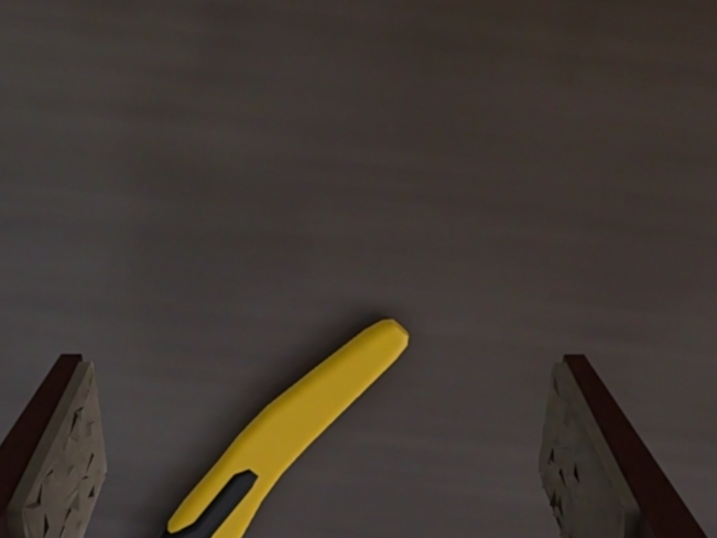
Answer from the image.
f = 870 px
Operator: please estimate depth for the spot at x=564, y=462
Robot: 13.7 centimetres
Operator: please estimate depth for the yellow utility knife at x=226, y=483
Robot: 23.7 centimetres
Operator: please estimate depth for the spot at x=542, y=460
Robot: 15.0 centimetres
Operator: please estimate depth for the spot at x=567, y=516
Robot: 13.5 centimetres
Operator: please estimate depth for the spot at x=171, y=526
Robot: 24.1 centimetres
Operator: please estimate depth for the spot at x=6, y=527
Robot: 10.7 centimetres
